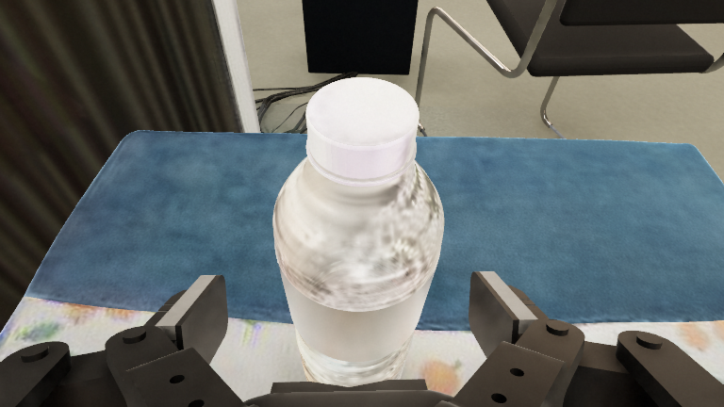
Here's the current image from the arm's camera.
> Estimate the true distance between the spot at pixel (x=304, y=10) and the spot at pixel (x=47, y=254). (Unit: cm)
144.5
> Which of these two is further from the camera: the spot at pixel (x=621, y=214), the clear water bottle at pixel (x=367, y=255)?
spot at pixel (x=621, y=214)
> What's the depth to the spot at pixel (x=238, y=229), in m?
0.346
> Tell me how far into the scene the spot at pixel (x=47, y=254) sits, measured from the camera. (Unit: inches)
12.8
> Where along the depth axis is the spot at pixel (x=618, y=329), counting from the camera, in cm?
29.5
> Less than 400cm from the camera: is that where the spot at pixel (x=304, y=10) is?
Yes.
